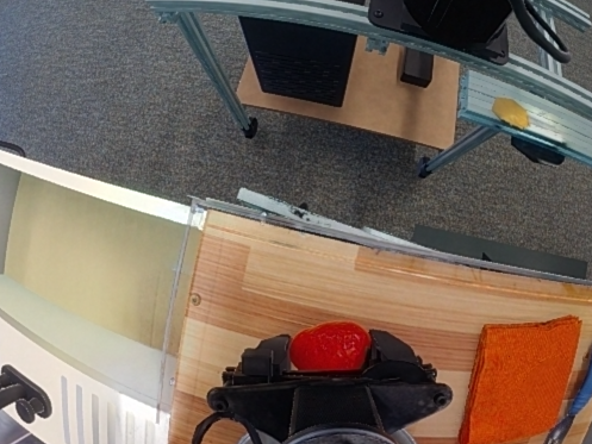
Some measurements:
Operator: Compute the x-y correction (tool frame, no approach) needed to point the gripper at the orange cloth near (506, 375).
Robot: right: 13.5 cm / down: 4.2 cm
Operator: Distance and direction, both horizontal and vertical, from the gripper's aim to the fork?
Robot: right: 22.9 cm / down: 7.6 cm
Operator: Teleop check — nudging the hand 0.7 cm forward, would it still be short of the orange cloth?
Robot: yes
Operator: How far is the fork in front of your fingers, counting only the direction they point?
Robot: 1.1 cm
